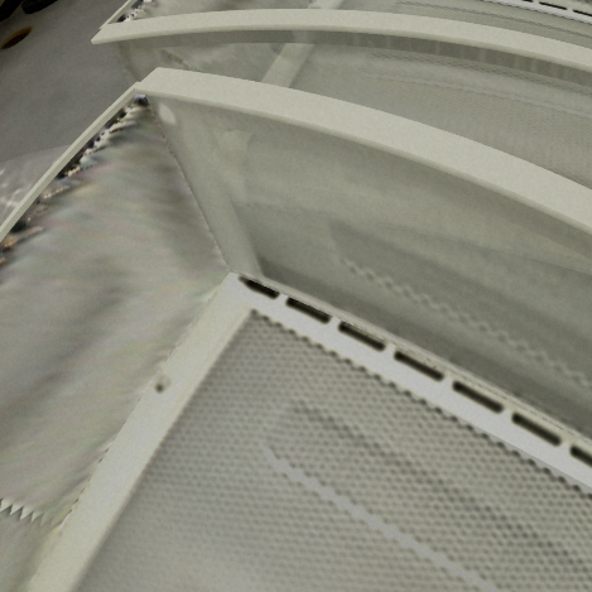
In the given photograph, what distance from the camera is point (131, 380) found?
0.626 ft

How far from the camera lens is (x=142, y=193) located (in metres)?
0.162

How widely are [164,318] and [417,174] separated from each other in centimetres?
11.6

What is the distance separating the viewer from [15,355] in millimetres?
137

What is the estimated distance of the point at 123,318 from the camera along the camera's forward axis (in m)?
0.175

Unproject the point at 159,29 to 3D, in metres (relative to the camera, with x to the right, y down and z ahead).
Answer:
(-0.044, -0.090, 0.158)

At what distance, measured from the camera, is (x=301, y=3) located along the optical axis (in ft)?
1.075

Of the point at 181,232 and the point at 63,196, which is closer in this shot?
the point at 63,196

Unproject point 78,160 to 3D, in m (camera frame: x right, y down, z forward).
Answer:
(-0.058, -0.039, 0.135)

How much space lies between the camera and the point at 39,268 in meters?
0.136

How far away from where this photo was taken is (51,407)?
6.15 inches

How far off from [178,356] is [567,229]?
15.3 cm

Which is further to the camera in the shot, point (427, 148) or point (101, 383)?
point (101, 383)

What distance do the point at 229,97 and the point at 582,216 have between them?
86 mm

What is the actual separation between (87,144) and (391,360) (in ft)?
0.411

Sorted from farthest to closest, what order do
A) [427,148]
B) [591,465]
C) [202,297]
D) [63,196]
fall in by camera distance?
[202,297] > [591,465] > [63,196] > [427,148]

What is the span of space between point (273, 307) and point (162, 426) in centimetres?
6.3

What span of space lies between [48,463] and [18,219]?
87 mm

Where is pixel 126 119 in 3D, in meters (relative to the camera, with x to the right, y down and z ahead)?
(-0.048, -0.053, 0.144)

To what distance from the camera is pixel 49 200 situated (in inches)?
5.17

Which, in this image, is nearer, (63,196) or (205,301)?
(63,196)

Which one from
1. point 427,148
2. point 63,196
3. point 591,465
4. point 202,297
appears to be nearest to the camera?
point 427,148

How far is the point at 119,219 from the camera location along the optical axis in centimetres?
15.7
